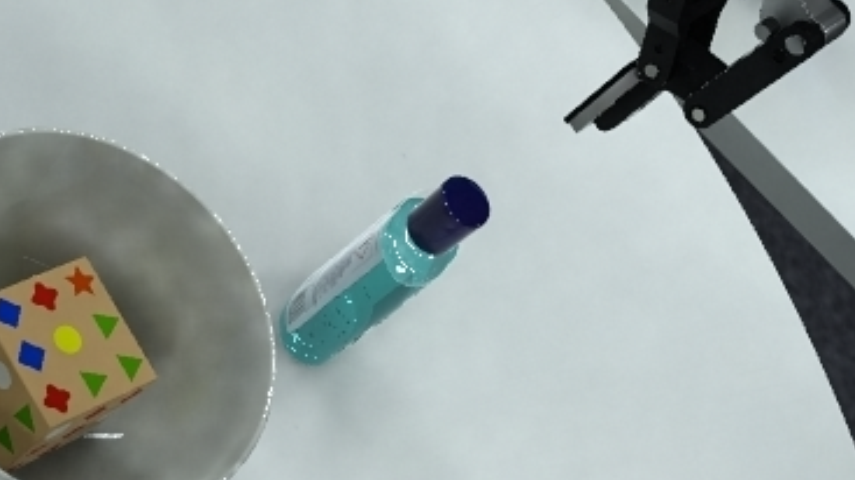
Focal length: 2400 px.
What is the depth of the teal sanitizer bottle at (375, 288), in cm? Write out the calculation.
Actual size ~ 3.4 cm
Endpoints: (344, 249), (394, 311)
Apparent size = sqrt((394 - 344)**2 + (311 - 249)**2) = 80 px
Depth = focal length * actual size / apparent size = 2400 * 3.4 / 80 = 102.0 cm
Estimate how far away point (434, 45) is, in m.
1.14
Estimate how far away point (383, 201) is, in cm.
108.1
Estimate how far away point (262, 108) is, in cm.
106.1
